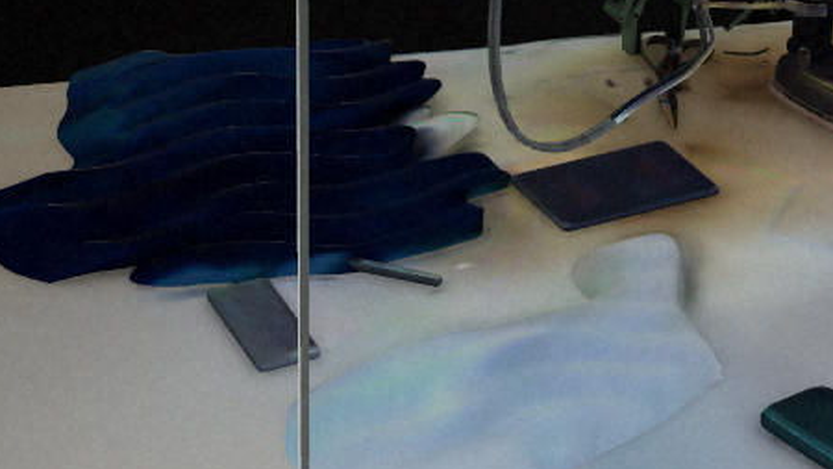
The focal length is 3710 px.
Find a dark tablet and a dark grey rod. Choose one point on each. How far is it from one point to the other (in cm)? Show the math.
Dark tablet: pixel (650, 178), depth ≈ 406.1 cm
Dark grey rod: pixel (384, 271), depth ≈ 387.1 cm
Difference across the image ≈ 30.4 cm
Depth difference = 406.1 − 387.1 = 19.0 cm
Total distance = √(difference across the image² + depth difference²) = √(30.4² + 19.0²) = 35.8 cm
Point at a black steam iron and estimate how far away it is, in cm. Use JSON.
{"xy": [815, 78], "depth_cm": 418.9}
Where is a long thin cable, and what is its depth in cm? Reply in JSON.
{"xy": [646, 97], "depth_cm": 391.1}
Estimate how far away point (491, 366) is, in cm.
370.7
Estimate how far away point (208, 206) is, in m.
3.942
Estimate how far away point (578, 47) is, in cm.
435.0
